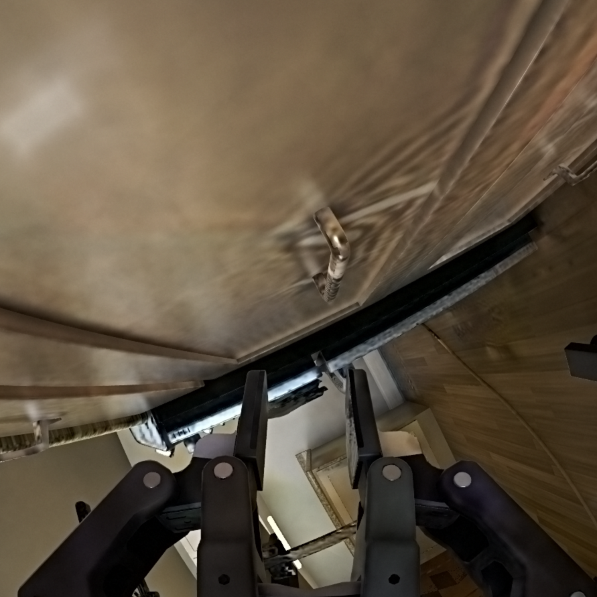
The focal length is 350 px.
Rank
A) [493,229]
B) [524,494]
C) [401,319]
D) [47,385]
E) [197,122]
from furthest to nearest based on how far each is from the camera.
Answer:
[524,494], [401,319], [493,229], [47,385], [197,122]

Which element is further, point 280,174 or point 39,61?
point 280,174

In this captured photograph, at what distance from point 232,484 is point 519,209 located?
0.56 m

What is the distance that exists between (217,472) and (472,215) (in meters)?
0.27

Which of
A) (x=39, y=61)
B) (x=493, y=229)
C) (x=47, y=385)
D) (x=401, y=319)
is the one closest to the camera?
(x=39, y=61)

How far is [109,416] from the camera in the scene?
1.216 ft

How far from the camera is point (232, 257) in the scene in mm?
138

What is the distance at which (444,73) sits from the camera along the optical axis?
7.8 centimetres

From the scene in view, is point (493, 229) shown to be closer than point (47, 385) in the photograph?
No

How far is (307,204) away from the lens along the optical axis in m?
0.12

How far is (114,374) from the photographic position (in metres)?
0.20

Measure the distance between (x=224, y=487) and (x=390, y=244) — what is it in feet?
0.68

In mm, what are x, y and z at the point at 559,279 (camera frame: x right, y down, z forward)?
(591, -32, 625)

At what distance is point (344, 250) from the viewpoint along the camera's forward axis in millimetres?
132

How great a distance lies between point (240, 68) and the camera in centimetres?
5.4

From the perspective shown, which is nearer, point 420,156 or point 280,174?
point 280,174

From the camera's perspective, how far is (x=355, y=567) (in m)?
0.07

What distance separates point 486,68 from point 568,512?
1.50 meters

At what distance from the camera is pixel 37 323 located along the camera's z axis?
9.9 centimetres

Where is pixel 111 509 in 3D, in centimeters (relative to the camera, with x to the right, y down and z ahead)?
(-4.6, 5.3, 6.6)

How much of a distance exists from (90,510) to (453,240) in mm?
964

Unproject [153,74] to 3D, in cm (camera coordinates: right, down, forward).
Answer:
(-2.5, -3.8, 4.6)

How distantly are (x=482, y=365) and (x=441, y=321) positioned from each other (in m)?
0.28
